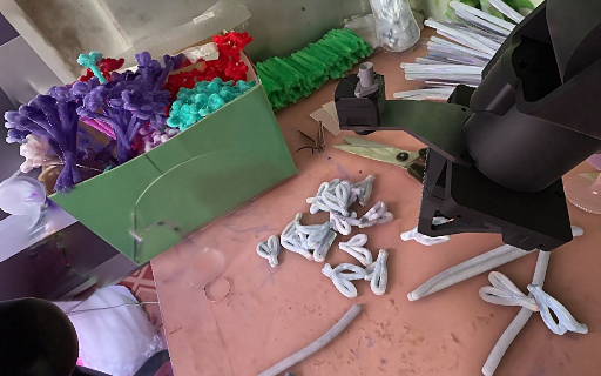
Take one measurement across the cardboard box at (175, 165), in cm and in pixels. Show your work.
Physical size: about 24.0 cm
Opposite edges: (81, 222), (272, 108)
Apparent size = sqrt((272 - 81)^2 + (222 - 108)^2) = 222 px
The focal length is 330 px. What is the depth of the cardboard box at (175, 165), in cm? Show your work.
Depth = focal length * physical size / apparent size = 330 * 24.0 / 222 = 35.7 cm
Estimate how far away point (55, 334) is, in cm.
40.6
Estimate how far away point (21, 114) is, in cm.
33.8
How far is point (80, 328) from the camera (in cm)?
86.7
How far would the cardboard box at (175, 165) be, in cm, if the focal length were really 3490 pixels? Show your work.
Depth = focal length * physical size / apparent size = 3490 * 24.0 / 222 = 377.3 cm
